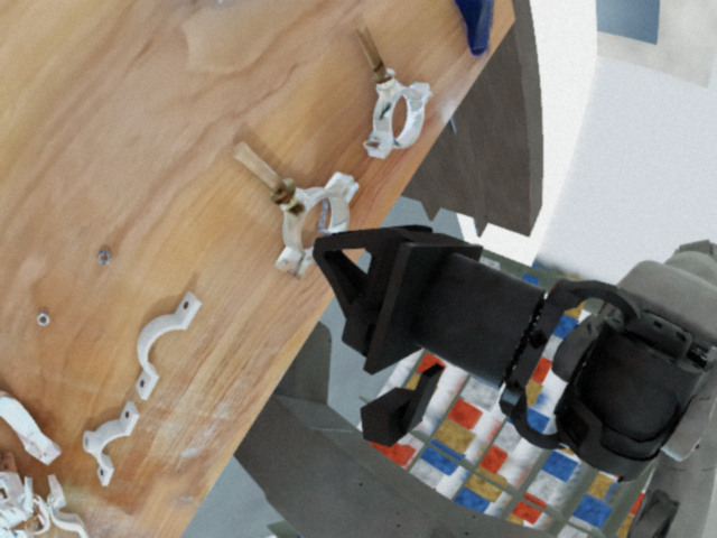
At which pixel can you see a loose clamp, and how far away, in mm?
(27,437), 115 mm

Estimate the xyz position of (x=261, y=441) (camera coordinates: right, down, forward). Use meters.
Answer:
(-0.182, 0.324, 0.546)

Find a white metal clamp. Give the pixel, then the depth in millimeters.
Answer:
(295, 203), 232 millimeters

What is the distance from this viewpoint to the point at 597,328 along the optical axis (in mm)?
147

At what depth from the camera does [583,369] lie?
0.432 ft

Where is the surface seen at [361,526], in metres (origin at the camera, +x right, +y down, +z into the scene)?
(0.004, 0.401, 0.407)

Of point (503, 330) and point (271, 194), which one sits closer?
point (503, 330)

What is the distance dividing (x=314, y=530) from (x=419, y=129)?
60.5 centimetres

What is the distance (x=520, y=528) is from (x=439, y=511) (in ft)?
0.812

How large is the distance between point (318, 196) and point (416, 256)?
0.127 m

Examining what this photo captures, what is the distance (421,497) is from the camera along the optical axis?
0.446 meters

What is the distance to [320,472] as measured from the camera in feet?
1.561

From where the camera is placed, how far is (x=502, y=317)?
0.451ft

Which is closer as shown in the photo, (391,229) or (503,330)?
(503,330)

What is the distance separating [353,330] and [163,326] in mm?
127

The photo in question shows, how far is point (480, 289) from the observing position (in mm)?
149

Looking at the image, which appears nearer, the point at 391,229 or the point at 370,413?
the point at 391,229

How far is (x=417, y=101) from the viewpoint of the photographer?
298mm

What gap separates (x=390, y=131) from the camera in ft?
0.910

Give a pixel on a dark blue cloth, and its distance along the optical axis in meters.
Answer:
(476, 22), 0.320 meters

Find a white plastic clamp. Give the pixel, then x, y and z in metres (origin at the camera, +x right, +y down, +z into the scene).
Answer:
(118,429), at (-0.177, 0.118, 0.177)
